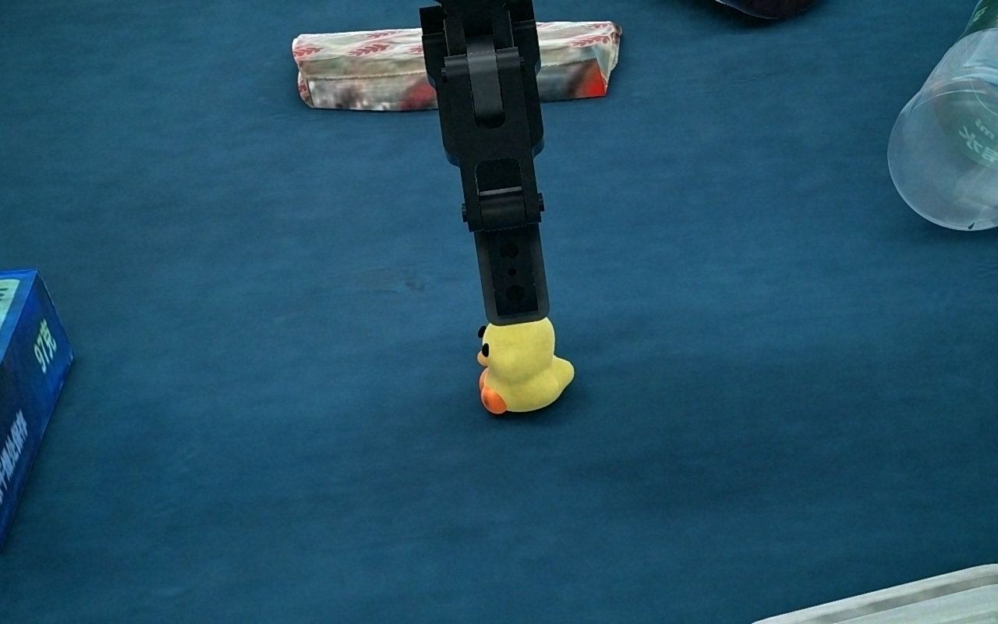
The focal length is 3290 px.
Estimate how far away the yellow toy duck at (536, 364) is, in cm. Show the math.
Physical span: about 3.0 cm
Edge pixels: (485, 370), (566, 361)
Apparent span = sqrt((566 - 485)^2 + (370 - 361)^2) = 81 px
Distance from the camera = focal length * physical span / apparent span = 3290 * 3.0 / 81 = 121.9 cm
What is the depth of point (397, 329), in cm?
125.8
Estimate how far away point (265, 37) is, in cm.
155.8
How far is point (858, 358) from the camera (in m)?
1.188
